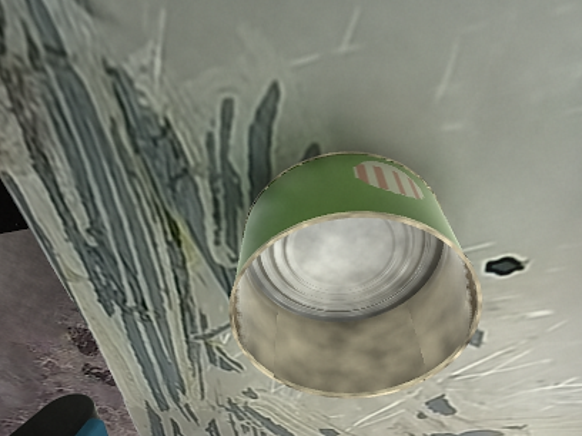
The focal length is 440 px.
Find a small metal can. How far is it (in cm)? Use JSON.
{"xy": [345, 235], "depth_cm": 21.9}
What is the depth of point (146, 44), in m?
0.18
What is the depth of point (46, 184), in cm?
22.1
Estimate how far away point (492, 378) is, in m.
0.28
